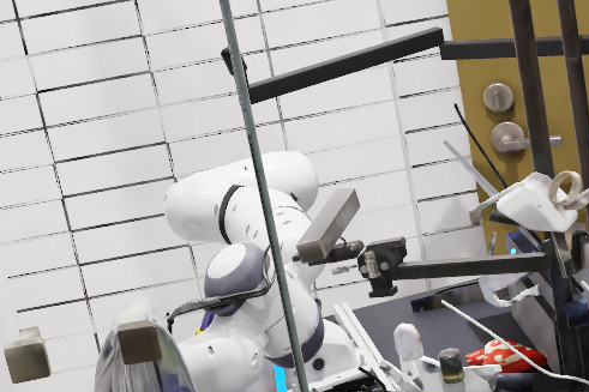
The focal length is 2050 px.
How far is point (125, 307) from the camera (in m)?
2.632
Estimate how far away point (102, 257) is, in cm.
416.5
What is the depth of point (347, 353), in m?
3.408
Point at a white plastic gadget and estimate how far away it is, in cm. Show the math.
Position in the image: (530, 198)
Edge pixels: (525, 227), (540, 173)
Size in the image = √((540 - 525)² + (227 - 173)²) = 56 px
Physical size ≈ 8.3 cm
Depth = focal length × physical size / size in the image = 2050 × 8.3 / 56 = 303.8 cm
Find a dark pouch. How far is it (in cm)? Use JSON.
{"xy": [517, 383], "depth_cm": 330.0}
